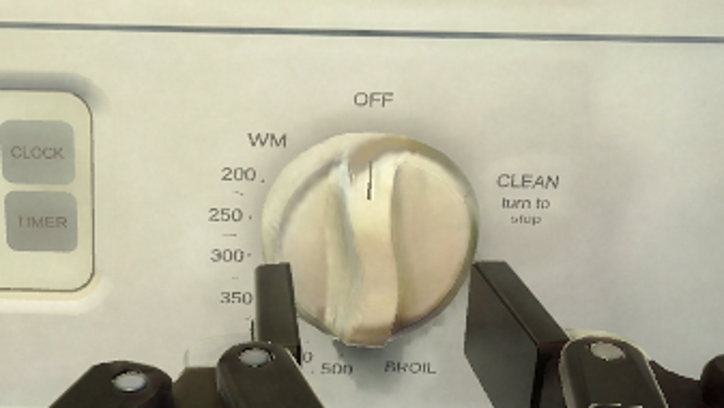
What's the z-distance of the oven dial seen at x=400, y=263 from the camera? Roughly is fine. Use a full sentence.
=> The oven dial seen at x=400, y=263 lies at roughly 21 cm from the camera.
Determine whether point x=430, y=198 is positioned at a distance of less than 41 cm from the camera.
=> yes
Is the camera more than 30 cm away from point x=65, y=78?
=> no
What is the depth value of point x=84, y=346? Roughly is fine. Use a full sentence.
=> From the lens, point x=84, y=346 is about 21 cm away.
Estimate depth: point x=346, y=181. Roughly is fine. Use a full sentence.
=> From the lens, point x=346, y=181 is about 19 cm away.
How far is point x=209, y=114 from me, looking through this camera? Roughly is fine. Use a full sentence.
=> From the lens, point x=209, y=114 is about 20 cm away.
